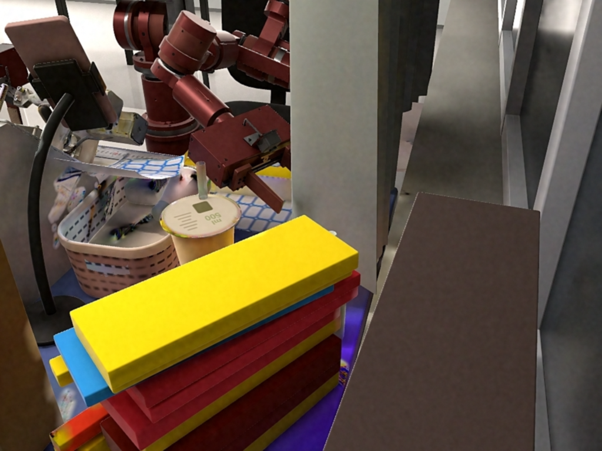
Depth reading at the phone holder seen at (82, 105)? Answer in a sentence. It's 77.6 centimetres away.
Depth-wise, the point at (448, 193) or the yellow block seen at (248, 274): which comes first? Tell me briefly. Looks like the yellow block seen at (248, 274).
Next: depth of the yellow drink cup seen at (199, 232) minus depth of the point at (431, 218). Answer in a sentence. The gap is 19.9 centimetres.
